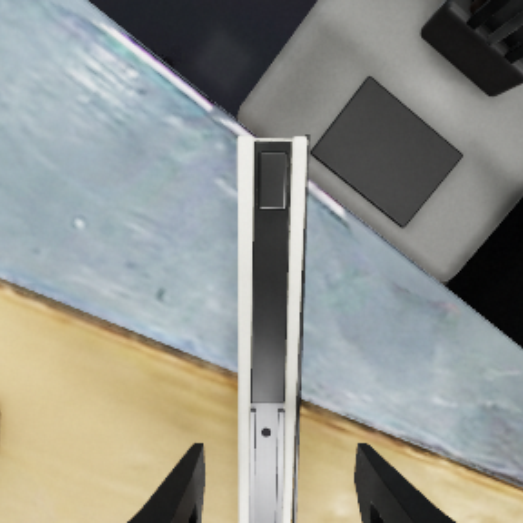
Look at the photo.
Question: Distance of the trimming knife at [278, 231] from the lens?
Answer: 4.1 inches

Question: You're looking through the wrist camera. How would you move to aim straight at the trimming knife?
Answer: 0.0 inches left; 2.6 inches up

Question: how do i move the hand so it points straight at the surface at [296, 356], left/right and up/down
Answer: 0.2 inches right; 1.2 inches up

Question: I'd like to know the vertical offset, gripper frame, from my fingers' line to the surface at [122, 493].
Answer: 0.8 inches down

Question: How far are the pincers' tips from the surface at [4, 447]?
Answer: 3.5 inches

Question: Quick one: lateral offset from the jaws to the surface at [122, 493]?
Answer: 2.0 inches left

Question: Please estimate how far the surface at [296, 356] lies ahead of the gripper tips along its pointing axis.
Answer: 0.3 inches

